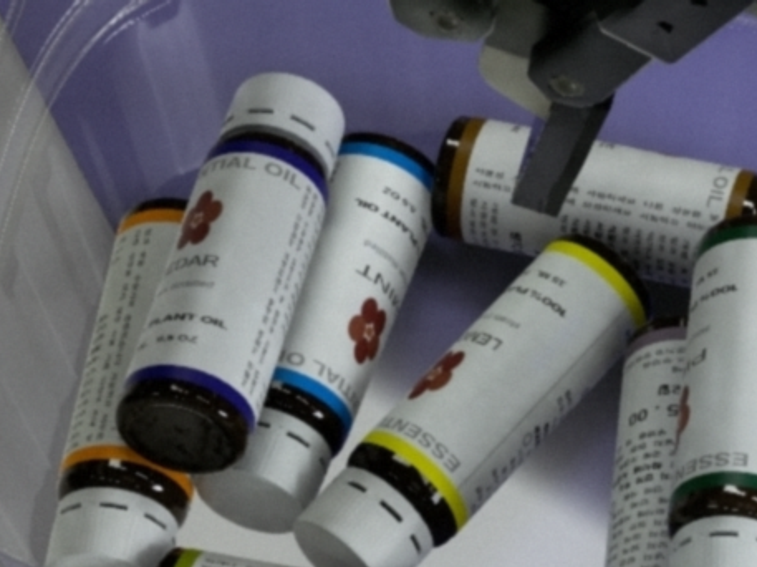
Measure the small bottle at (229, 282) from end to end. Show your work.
Physical size ≈ 6.6 cm
Opposite edges: (168, 469), (279, 134)
Apparent size = √((279 − 168)² + (469 − 134)²) = 353 px
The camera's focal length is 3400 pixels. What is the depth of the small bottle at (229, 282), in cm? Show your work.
Distance = focal length × physical size ÷ apparent size = 3400 × 6.6 ÷ 353 = 63.6 cm
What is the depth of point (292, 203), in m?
0.61
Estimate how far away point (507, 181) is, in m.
0.64
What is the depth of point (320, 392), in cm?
61.2
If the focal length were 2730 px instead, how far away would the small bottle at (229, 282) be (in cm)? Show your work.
Distance = focal length × physical size ÷ apparent size = 2730 × 6.6 ÷ 353 = 51.0 cm
